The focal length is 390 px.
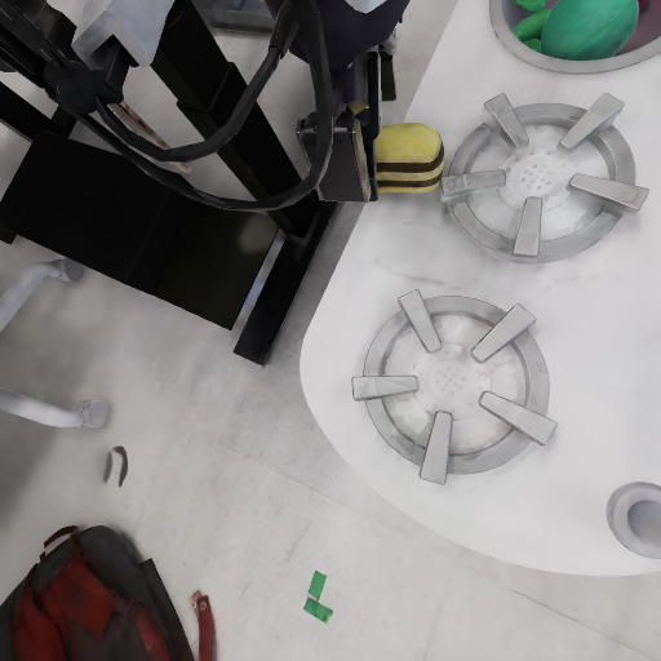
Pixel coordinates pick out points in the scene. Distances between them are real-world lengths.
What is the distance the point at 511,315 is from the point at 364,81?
0.176 meters

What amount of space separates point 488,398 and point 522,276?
0.101 metres

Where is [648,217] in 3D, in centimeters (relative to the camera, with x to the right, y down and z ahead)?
(23.1, -8.2, 28.3)

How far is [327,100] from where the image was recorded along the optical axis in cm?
11.2

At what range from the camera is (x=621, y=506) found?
9.78 inches

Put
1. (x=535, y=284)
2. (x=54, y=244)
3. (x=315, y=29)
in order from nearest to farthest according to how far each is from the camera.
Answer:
(x=315, y=29) < (x=535, y=284) < (x=54, y=244)

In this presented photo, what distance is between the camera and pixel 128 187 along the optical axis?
0.850 metres

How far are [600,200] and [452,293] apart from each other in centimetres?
11.7

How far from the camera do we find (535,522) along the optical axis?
0.263 meters

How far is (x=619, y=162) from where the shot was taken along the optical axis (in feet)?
0.934

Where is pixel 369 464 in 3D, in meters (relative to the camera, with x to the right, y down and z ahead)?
(0.030, 0.103, 0.299)

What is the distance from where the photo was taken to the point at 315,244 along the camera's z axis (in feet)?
2.703

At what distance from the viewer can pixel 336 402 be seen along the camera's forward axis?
12.46 inches

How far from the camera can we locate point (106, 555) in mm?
761

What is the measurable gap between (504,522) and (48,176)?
113.7 cm

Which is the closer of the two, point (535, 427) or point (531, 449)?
point (535, 427)

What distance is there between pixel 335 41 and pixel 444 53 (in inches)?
9.04

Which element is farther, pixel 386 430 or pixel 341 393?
pixel 341 393

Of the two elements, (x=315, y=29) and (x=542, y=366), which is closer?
(x=315, y=29)

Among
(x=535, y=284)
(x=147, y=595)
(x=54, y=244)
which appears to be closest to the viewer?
(x=535, y=284)

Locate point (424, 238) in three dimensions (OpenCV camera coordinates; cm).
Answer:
(7.8, -7.7, 32.5)

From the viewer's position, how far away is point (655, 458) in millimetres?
253

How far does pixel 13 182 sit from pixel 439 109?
3.507 feet
